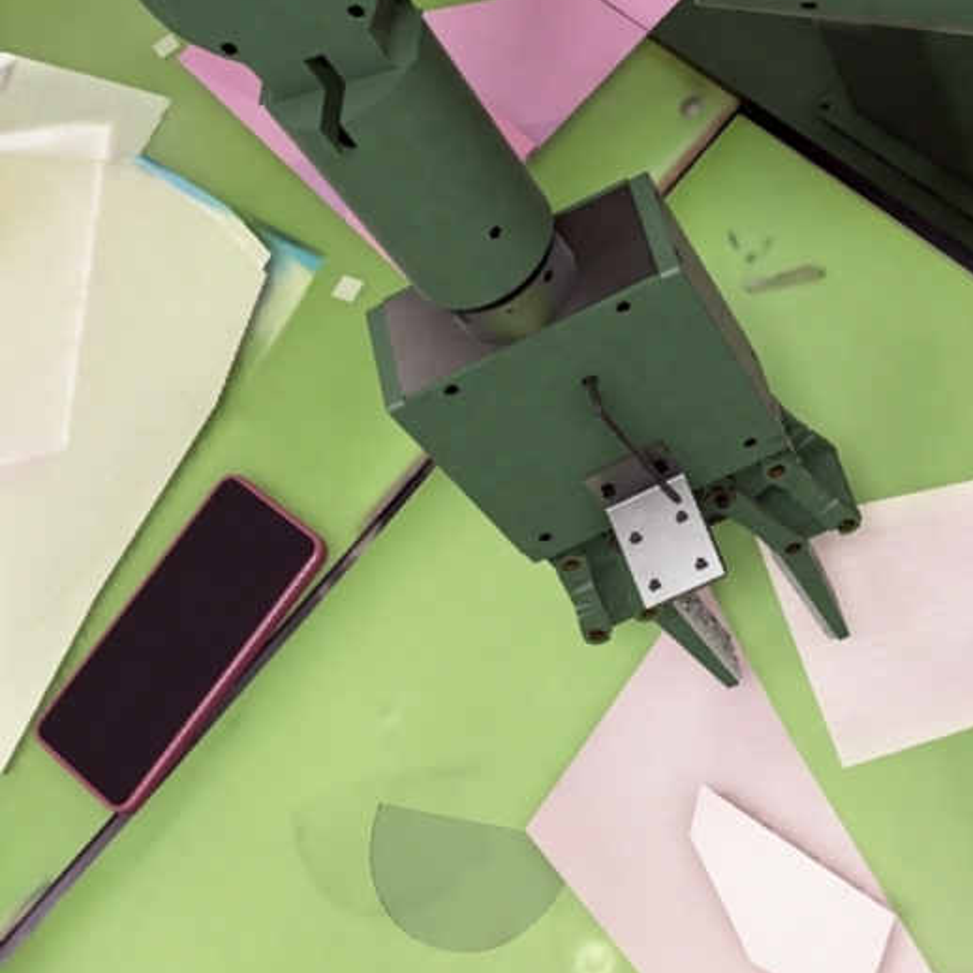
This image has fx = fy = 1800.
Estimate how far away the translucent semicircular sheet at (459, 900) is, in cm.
74.4
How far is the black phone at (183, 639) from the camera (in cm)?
82.1
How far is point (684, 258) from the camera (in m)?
0.50
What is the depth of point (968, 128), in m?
1.26
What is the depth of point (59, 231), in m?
0.92
